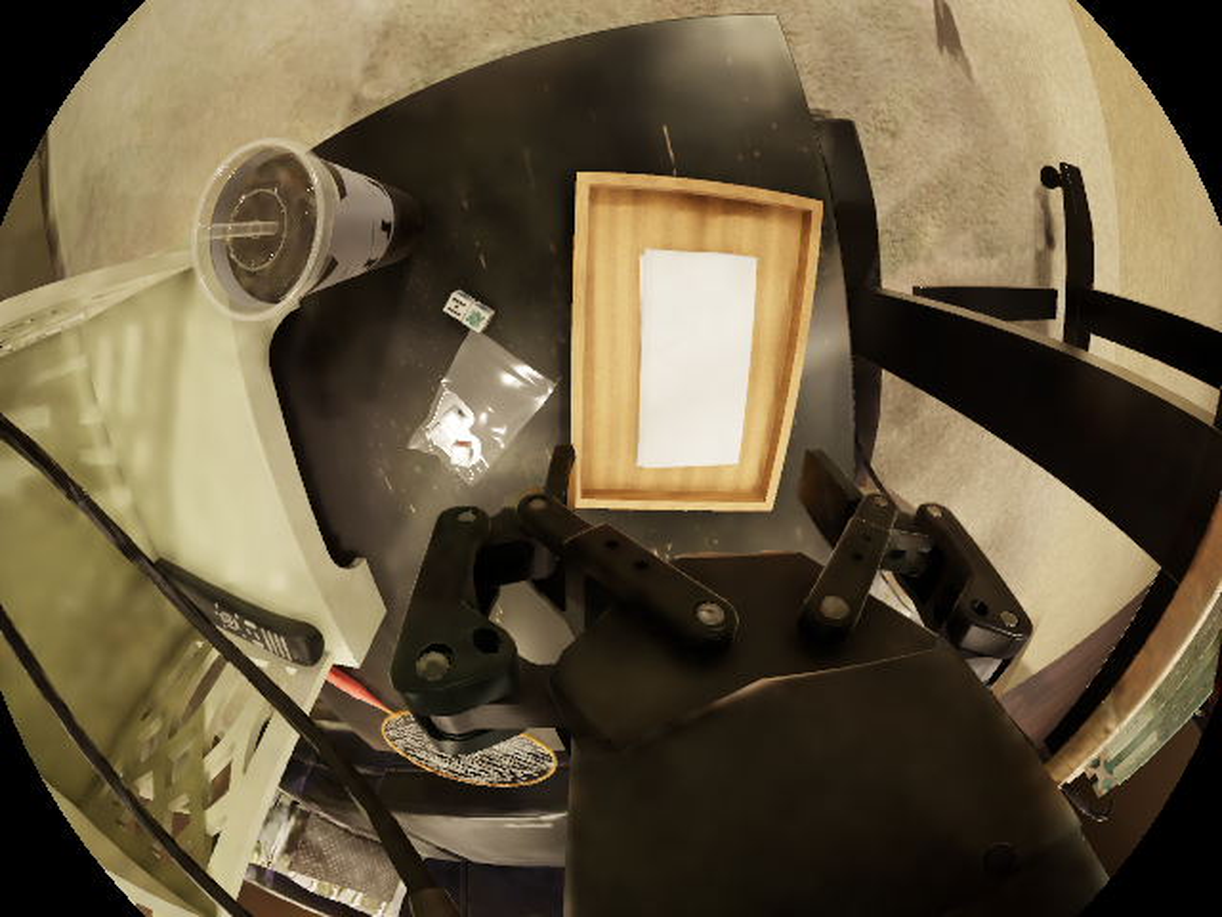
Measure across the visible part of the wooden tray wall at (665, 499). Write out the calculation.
Physical span: about 15.3 cm
Opposite edges: (580, 498), (763, 502)
Span in the image = sqrt((763 - 580)^2 + (502 - 498)^2) = 183 px
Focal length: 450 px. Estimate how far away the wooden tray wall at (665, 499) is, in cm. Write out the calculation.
Distance from the camera = focal length * physical span / span in the image = 450 * 15.3 / 183 = 37.6 cm
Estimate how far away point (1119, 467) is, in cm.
16.5
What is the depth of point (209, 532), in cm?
30.0
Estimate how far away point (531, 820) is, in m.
0.79
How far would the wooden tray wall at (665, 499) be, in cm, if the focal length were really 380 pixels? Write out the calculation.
Distance from the camera = focal length * physical span / span in the image = 380 * 15.3 / 183 = 31.8 cm
